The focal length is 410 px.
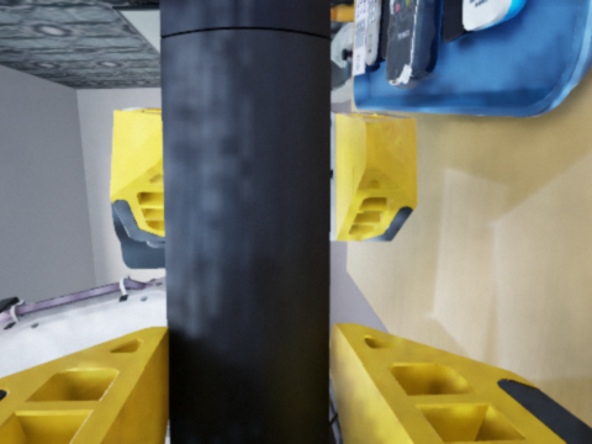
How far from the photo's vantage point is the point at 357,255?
2.017 feet

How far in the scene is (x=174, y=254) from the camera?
88 mm

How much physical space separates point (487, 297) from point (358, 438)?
0.777 ft

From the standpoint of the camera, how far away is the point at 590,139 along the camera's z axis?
0.661 feet

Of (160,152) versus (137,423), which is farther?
(160,152)

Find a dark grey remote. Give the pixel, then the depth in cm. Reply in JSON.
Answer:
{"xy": [406, 49], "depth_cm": 32.8}

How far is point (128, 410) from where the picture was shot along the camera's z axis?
63 millimetres

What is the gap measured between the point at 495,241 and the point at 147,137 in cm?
23.0

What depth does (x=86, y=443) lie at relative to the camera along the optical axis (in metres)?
0.052

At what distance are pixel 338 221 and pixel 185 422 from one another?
0.110m

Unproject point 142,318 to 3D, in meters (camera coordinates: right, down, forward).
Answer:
(-0.113, 0.071, 0.296)

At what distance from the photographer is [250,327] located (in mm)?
87

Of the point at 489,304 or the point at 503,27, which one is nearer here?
the point at 503,27

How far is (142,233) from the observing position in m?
0.175

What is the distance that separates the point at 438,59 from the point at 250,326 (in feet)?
1.041

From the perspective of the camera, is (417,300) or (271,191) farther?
(417,300)

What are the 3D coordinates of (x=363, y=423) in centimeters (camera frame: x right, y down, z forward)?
(1.2, 3.6, 7.6)

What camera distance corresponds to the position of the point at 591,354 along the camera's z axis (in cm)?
20.4
